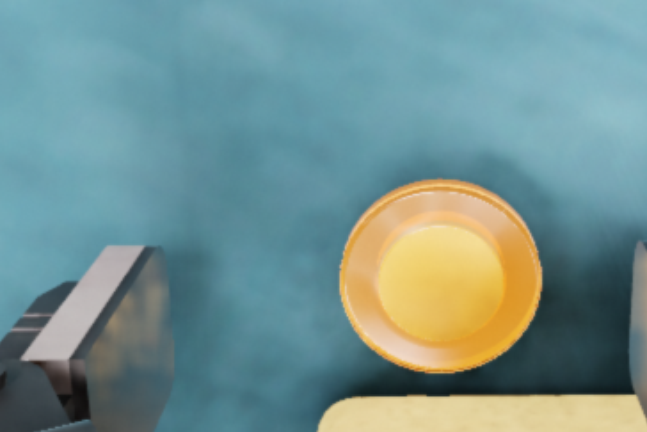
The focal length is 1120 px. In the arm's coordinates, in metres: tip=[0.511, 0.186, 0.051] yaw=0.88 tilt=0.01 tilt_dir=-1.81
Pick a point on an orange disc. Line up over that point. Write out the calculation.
Orange disc: pixel (438, 255)
Going straight down, the gripper lands at: (404, 292)
Offset right in the image ≈ 0.005 m
Offset up in the image ≈ 0.007 m
Image right, in the arm's axes = (cos(yaw), sin(yaw)) = (cos(0.88), sin(0.88)) = (0.637, 0.771)
Image up, in the arm's axes = (-sin(yaw), cos(yaw)) = (-0.771, 0.637)
Move = offset right * image right + offset up * image up = 0.005 * (0.637, 0.771) + 0.007 * (-0.771, 0.637) = (-0.002, 0.008) m
Goal = tip + move = (0.511, 0.186) + (-0.002, 0.008) = (0.509, 0.194) m
Distance to move = sqrt((-0.002)^2 + 0.008^2) = 0.008 m
Lined up before the move (within 0.02 m)? 0.008 < 0.02, so yes
